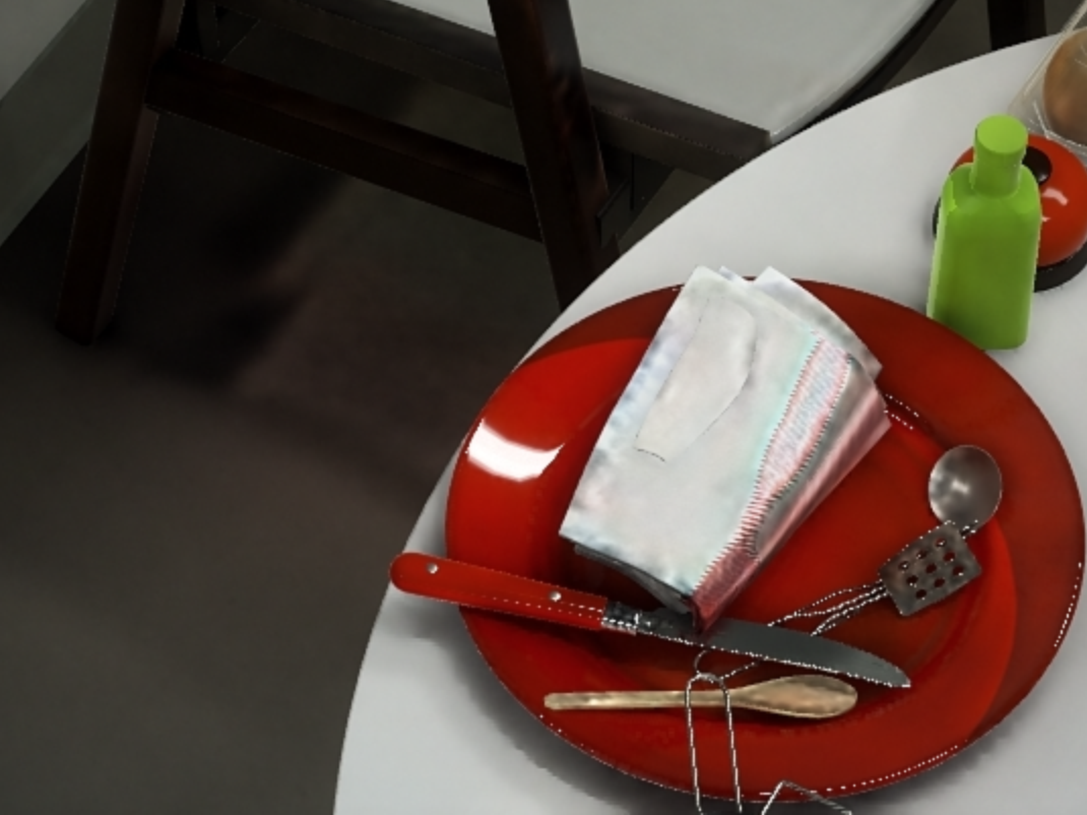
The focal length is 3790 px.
the wooden spoon at 829,704 distance from the red handled knife at 620,618	0.1 meters.
the folded napkin at 781,364_width	0.1 meters.
viewer distance to the green bottle at 976,301	1.6 meters.
